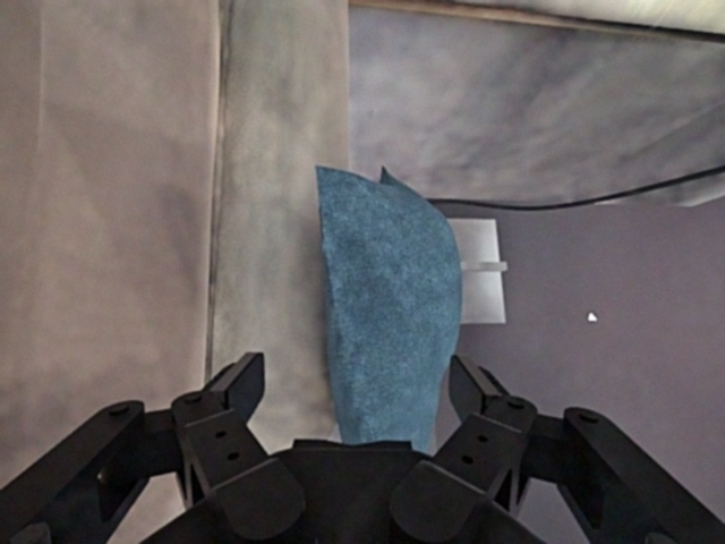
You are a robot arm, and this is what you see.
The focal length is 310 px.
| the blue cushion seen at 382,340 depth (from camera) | 24 centimeters |
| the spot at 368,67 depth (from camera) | 98 centimeters |
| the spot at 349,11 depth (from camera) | 81 centimeters |
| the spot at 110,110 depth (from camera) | 14 centimeters |
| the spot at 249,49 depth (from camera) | 34 centimeters |
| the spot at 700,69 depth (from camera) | 102 centimeters |
